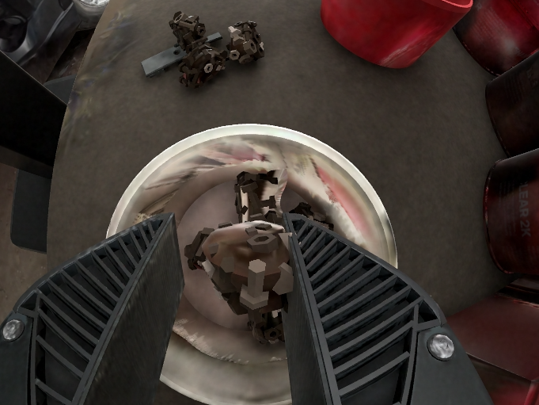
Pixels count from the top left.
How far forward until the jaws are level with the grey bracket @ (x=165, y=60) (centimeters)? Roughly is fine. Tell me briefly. The grey bracket @ (x=165, y=60): 13 centimeters.
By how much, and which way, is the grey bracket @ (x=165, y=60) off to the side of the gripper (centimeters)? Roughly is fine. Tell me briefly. I'd say 6 centimeters to the left.
